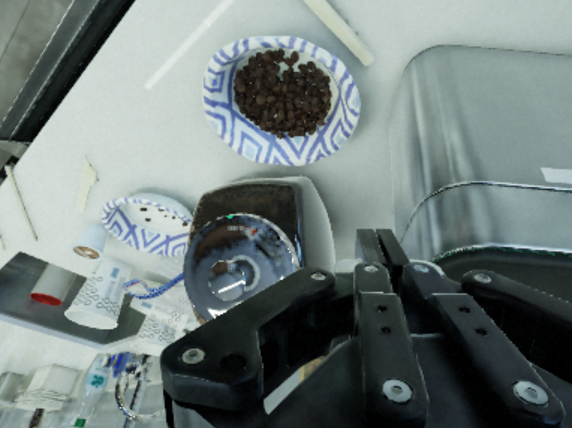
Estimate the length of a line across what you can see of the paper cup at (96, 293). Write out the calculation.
Physical span ~ 13.3 cm
Edges: (89, 325), (106, 257)
Apparent span = sqrt((106 - 89)**2 + (325 - 257)**2) = 70 px
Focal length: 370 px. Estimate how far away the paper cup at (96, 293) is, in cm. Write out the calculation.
Distance from the camera = focal length * physical span / apparent span = 370 * 13.3 / 70 = 70.3 cm
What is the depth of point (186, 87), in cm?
39.5
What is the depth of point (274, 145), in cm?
42.0
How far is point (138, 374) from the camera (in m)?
1.082
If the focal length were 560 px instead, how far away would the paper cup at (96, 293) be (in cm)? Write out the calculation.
Distance from the camera = focal length * physical span / apparent span = 560 * 13.3 / 70 = 106.4 cm
